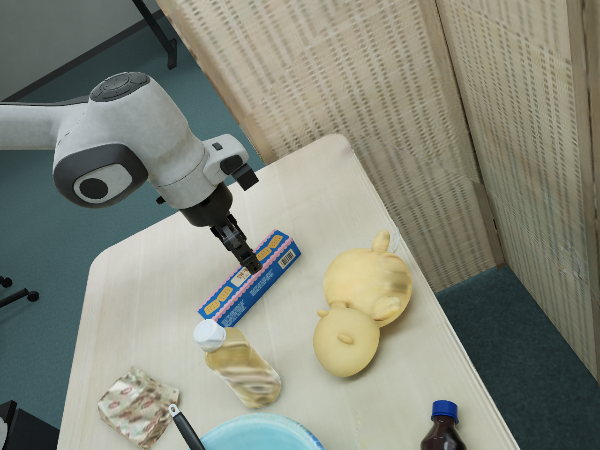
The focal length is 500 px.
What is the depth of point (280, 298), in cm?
89.3
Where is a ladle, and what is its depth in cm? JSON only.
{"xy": [187, 433], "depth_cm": 65.3}
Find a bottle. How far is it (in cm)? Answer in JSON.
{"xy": [266, 384], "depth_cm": 73.0}
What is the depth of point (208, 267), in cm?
103.9
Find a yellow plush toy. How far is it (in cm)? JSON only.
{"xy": [353, 342], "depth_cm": 67.2}
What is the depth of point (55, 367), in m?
2.248
